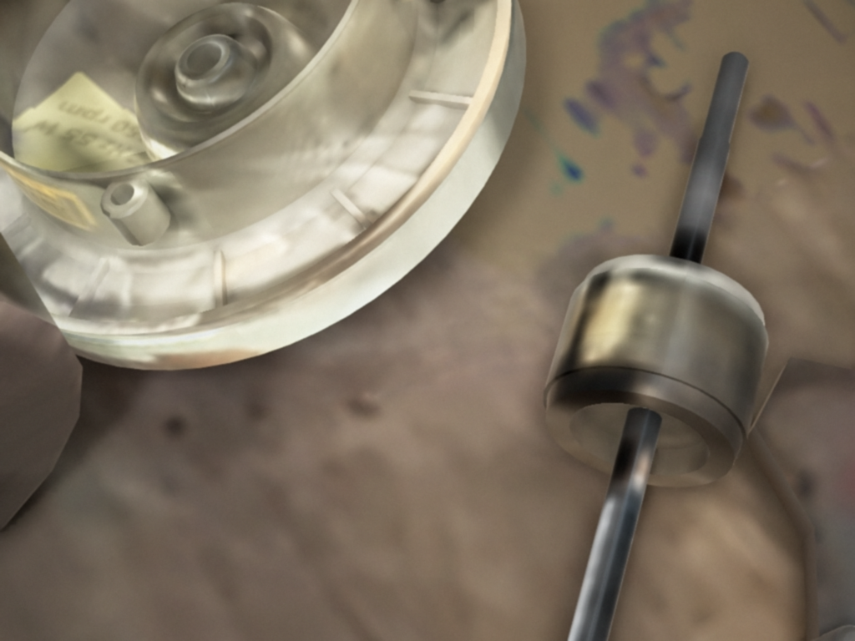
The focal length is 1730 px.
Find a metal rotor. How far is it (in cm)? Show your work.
Location: (690, 371)
Endpoints: (562, 326), (763, 370)
Size in the image = √((763 - 562)² + (370 - 326)²) = 206 px
True size ≈ 3.7 cm
Distance from the camera = focal length · true size / size in the image = 1730 · 3.7 / 206 = 31.1 cm
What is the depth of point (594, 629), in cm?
29.4
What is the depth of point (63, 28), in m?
0.348
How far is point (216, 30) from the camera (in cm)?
33.6
